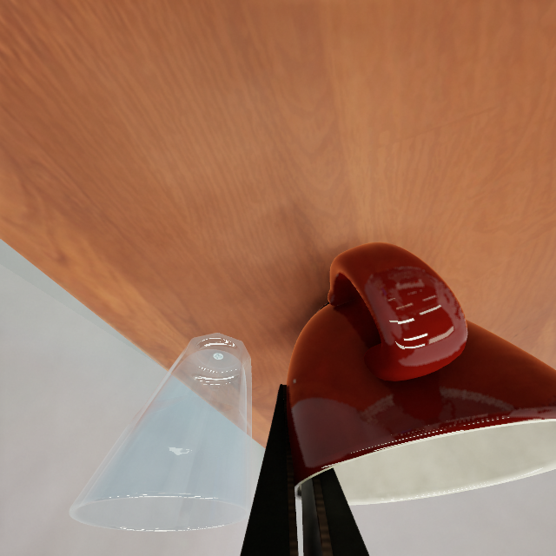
What is the distance between the camera and the point at (x=48, y=28)? -> That's 68 millimetres.
What's the depth to the clear cup at (x=198, y=442)? -> Roughly 81 millimetres.
Depth estimate for the point at (x=486, y=473), please. -> Depth: 82 millimetres.
